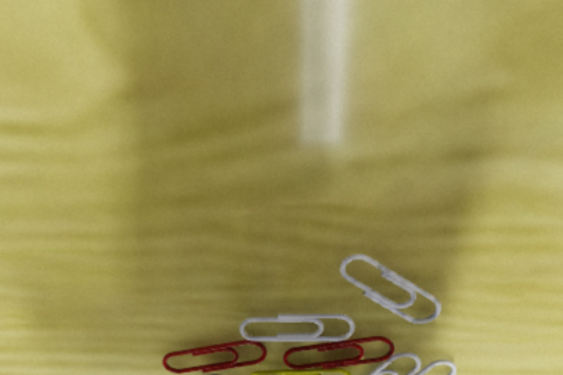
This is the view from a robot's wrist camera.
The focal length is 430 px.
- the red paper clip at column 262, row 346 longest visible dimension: 0.029 m
